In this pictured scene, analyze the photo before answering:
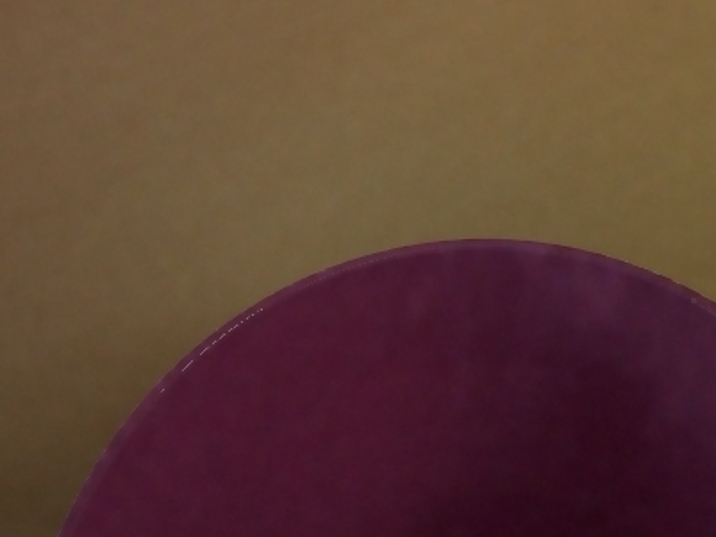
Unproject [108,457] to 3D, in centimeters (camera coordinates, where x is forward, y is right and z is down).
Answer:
(9.2, -2.3, 1.7)

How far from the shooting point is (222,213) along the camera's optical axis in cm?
21.4

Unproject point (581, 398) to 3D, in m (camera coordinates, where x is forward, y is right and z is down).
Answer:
(0.115, 0.027, 0.016)

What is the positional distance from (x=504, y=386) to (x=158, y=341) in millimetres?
97

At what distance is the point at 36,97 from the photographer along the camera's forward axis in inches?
9.49

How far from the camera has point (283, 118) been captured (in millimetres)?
228

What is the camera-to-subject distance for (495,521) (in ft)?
0.470

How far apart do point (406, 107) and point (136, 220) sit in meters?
0.066

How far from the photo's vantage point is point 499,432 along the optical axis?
4.95 inches

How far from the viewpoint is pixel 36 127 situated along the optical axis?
23.5 centimetres

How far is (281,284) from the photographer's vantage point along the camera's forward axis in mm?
201

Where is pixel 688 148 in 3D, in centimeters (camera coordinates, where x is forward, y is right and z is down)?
(20.9, 7.4, -2.7)

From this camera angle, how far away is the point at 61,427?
0.189 m

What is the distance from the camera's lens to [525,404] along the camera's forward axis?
0.120 meters
